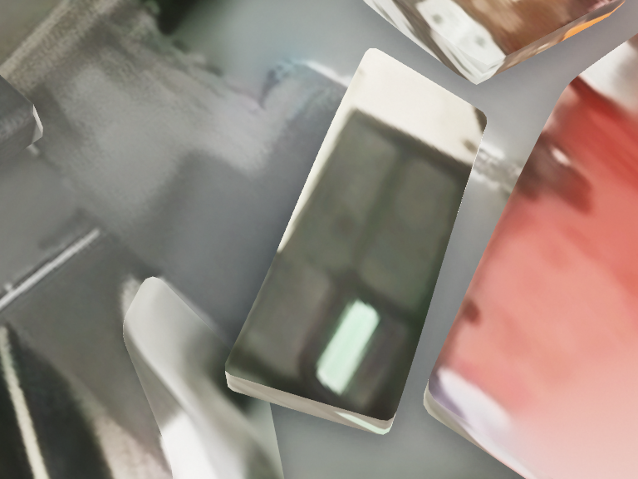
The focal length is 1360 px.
I want to know how far the glossy rectangular slab seen at [395, 128] is from the camera.
42 cm
Checking: how far is point [605, 207] from my camera right now?
41 cm
How far from the camera would you say point [308, 394] is?
40 cm
What's the distance to point [401, 211] from the camera position?
42 cm
